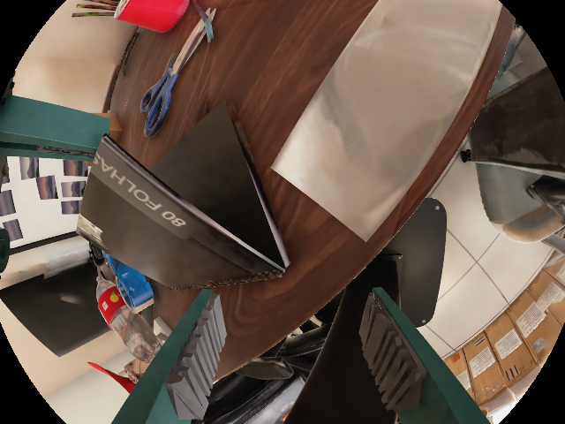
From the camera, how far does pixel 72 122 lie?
0.211ft

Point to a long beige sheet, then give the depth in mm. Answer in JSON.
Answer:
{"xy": [382, 64], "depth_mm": 117}

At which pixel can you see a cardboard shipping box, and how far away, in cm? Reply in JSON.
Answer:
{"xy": [472, 347], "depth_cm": 69.7}

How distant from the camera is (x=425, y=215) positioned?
1.688ft

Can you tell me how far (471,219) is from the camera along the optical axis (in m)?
0.718

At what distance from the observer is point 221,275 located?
0.190 meters

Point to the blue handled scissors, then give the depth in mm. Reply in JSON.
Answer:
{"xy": [162, 90], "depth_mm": 213}

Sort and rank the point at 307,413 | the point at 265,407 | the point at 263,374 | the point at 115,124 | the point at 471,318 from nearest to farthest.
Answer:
the point at 307,413 → the point at 115,124 → the point at 263,374 → the point at 265,407 → the point at 471,318

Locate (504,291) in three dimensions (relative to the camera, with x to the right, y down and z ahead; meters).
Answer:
(1.269, 0.451, 0.638)

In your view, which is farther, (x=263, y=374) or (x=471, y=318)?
(x=471, y=318)

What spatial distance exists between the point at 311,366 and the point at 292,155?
0.823m

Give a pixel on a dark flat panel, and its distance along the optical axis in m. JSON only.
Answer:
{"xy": [63, 294], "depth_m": 0.390}

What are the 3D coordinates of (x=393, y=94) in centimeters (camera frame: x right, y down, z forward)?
(8.1, -8.6, 12.0)

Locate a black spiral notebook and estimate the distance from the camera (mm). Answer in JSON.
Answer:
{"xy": [192, 224], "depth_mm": 122}

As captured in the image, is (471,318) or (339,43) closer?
(339,43)

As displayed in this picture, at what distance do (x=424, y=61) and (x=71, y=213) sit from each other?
765 millimetres

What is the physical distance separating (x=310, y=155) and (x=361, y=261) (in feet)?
0.313

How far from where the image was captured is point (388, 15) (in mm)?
100

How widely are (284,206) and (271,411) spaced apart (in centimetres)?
88.8

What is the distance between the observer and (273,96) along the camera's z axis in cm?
16.4

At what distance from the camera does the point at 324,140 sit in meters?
0.151

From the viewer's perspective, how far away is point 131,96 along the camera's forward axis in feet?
0.897
